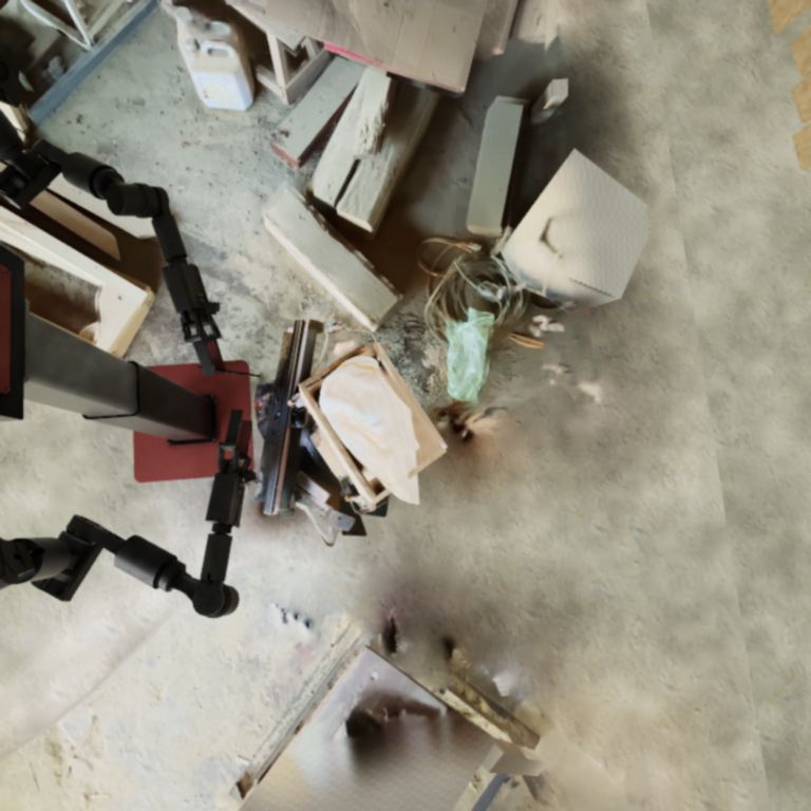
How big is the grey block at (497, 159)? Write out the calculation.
Actual span: about 58.7 cm
Edges: (484, 234), (508, 103)
Apparent span = sqrt((508 - 484)^2 + (234 - 103)^2) = 133 px
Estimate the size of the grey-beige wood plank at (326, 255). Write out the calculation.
Actual span: about 66.1 cm
Edges: (272, 201), (386, 315)
Apparent span = sqrt((386 - 272)^2 + (315 - 201)^2) = 161 px
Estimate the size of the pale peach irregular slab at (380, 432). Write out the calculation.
Actual span: about 28.8 cm
Edges: (337, 367), (419, 491)
Apparent span = sqrt((419 - 337)^2 + (491 - 367)^2) = 149 px
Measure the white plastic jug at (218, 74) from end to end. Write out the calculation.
Actual span: about 30.6 cm
Edges: (207, 40), (230, 108)
Apparent span = sqrt((230 - 207)^2 + (108 - 40)^2) = 72 px
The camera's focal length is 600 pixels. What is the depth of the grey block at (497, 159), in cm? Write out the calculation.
Distance = focal length * actual span / apparent span = 600 * 58.7 / 133 = 264.8 cm
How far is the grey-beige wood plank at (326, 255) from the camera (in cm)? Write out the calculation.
Distance = focal length * actual span / apparent span = 600 * 66.1 / 161 = 246.3 cm
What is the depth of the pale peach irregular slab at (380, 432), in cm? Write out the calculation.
Distance = focal length * actual span / apparent span = 600 * 28.8 / 149 = 116.0 cm
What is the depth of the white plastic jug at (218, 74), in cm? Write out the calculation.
Distance = focal length * actual span / apparent span = 600 * 30.6 / 72 = 255.0 cm
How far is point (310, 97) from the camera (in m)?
2.596
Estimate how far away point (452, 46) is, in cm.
216.7
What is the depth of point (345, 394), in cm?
110.9
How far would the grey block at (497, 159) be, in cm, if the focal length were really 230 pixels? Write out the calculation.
Distance = focal length * actual span / apparent span = 230 * 58.7 / 133 = 101.5 cm
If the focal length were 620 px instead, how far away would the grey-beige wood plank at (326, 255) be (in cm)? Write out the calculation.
Distance = focal length * actual span / apparent span = 620 * 66.1 / 161 = 254.5 cm
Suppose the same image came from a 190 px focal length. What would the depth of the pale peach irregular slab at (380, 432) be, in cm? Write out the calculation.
Distance = focal length * actual span / apparent span = 190 * 28.8 / 149 = 36.7 cm
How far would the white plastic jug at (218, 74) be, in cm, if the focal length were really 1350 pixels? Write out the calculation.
Distance = focal length * actual span / apparent span = 1350 * 30.6 / 72 = 573.8 cm
